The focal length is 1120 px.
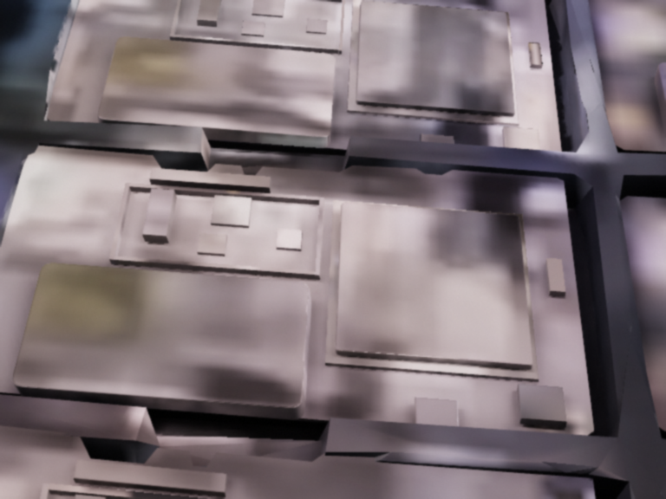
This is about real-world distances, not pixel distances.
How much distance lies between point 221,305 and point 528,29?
133 mm

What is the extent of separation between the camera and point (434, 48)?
0.304 metres

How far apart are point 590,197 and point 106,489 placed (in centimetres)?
13.3

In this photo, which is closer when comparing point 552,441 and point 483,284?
point 552,441

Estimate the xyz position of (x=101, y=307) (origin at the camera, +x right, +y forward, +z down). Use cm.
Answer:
(-4.9, 23.7, 1.2)

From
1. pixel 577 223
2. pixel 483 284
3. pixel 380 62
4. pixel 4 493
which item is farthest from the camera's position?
pixel 380 62

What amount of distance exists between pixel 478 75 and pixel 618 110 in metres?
0.038

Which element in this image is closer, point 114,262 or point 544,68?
point 114,262

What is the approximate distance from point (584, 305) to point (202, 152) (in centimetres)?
9.9

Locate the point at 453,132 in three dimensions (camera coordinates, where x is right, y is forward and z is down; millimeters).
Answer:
(31, 287, -30)

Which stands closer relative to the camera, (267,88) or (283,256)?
(283,256)

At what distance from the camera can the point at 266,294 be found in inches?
9.46

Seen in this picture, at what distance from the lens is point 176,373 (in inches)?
8.92

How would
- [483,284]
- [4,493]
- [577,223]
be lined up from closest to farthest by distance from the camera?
[4,493] → [483,284] → [577,223]

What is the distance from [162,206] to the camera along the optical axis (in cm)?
25.9

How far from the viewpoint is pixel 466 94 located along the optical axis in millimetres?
293

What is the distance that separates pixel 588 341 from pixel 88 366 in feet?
0.358

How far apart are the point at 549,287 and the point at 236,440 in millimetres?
77

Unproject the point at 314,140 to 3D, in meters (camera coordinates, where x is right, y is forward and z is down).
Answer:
(-0.005, 0.279, -0.027)

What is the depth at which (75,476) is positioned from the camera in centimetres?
21.1

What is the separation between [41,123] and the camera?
279 mm

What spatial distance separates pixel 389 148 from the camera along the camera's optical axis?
0.274 metres

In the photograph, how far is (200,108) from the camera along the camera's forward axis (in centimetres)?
28.3
